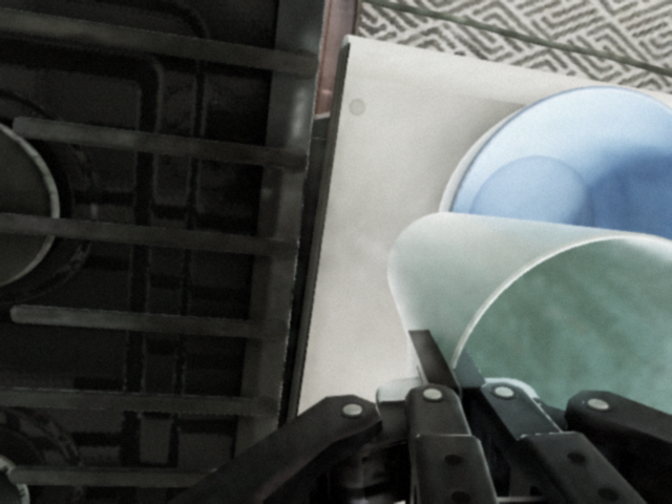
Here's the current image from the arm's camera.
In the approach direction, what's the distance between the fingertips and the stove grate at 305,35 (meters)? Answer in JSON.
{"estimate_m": 0.158}
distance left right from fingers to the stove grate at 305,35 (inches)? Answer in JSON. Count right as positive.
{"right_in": -1.7}
